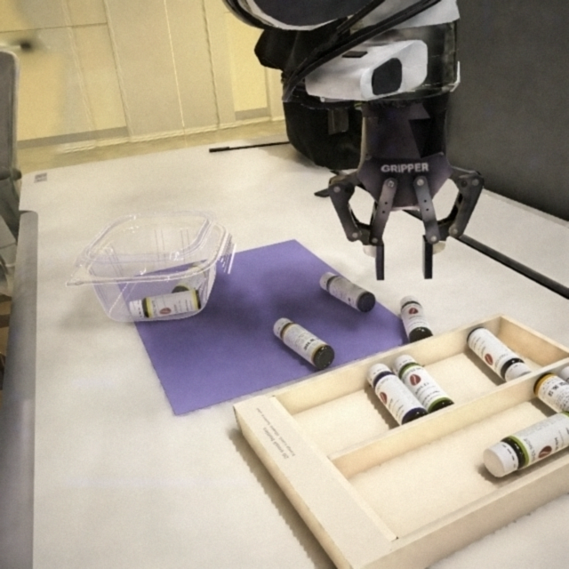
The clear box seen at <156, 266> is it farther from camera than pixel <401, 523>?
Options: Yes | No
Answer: Yes
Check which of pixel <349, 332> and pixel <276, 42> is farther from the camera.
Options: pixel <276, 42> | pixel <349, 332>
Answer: pixel <276, 42>
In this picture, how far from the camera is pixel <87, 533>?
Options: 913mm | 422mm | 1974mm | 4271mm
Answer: 422mm
